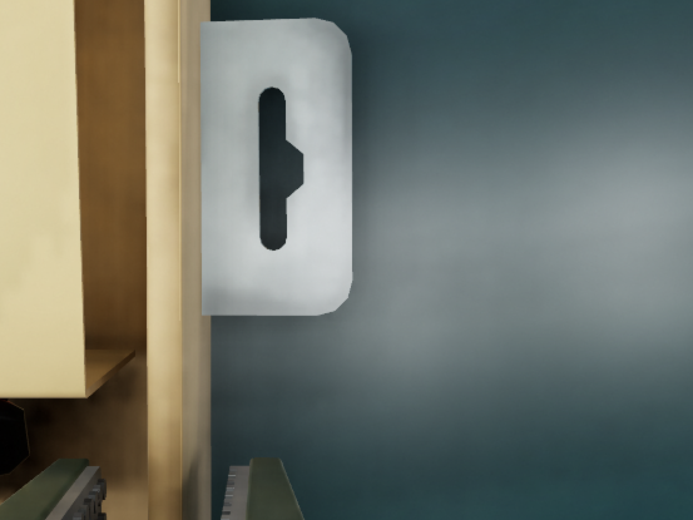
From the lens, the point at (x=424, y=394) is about 0.223 m away.
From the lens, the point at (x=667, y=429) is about 0.226 m away.
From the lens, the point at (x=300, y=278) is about 0.193 m away.
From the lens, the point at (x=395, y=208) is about 0.222 m away.
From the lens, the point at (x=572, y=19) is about 0.223 m away.
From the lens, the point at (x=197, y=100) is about 0.184 m away.
